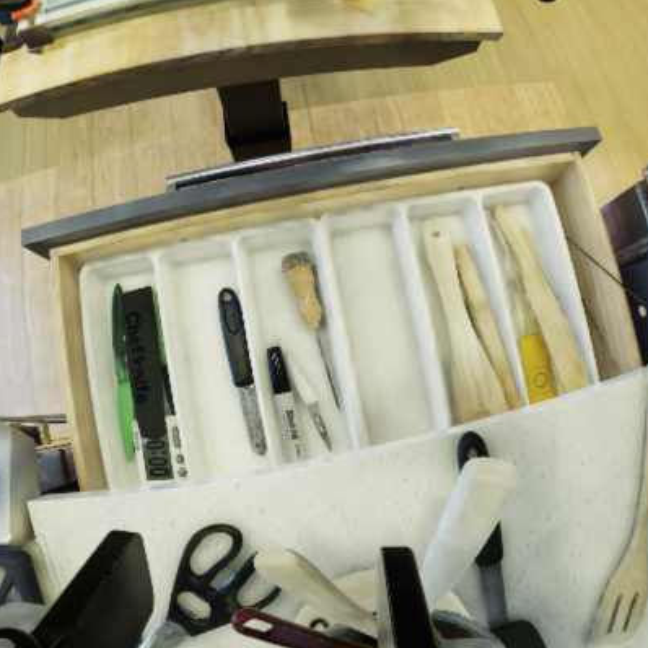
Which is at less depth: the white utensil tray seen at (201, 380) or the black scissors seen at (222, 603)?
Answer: The black scissors.
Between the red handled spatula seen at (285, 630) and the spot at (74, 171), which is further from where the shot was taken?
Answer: The spot at (74, 171).
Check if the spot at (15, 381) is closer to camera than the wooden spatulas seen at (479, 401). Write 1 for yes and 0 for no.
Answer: 0
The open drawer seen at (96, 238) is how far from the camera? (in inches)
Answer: Approximately 19.2in.
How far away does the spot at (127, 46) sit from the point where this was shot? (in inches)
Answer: Approximately 18.1in.
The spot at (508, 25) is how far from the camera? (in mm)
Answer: Approximately 1457mm.
